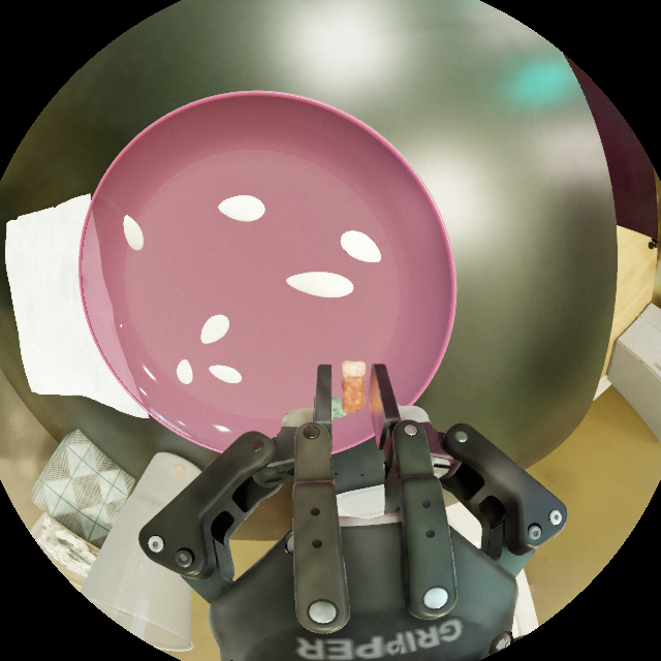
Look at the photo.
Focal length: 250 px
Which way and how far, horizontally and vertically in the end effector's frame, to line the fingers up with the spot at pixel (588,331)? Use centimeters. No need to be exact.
right 20, up 2
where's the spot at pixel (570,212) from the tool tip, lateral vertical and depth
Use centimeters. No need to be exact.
right 13, up 10, forward 1
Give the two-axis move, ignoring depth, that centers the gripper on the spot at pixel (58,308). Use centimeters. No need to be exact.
left 22, up 4
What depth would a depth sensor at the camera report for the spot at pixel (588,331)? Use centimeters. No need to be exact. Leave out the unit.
12
